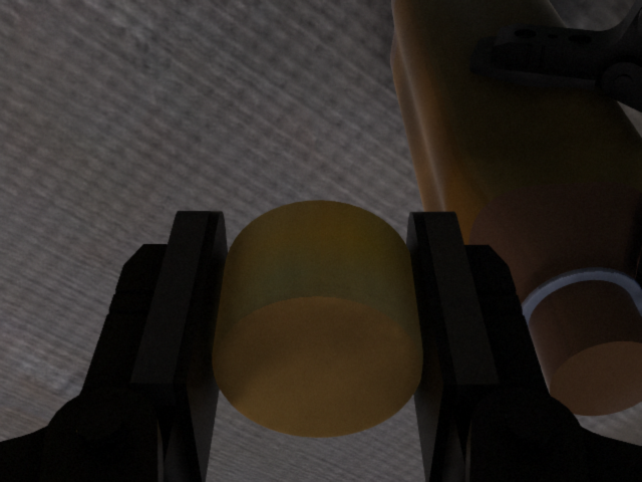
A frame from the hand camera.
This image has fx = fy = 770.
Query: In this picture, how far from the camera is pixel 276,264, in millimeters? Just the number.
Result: 104
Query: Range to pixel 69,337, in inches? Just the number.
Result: 18.0
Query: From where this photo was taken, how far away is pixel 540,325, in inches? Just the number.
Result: 7.3
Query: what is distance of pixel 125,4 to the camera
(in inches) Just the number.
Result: 12.9
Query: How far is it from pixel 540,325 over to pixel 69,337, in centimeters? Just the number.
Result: 34.1
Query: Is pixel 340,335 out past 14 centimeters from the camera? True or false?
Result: false
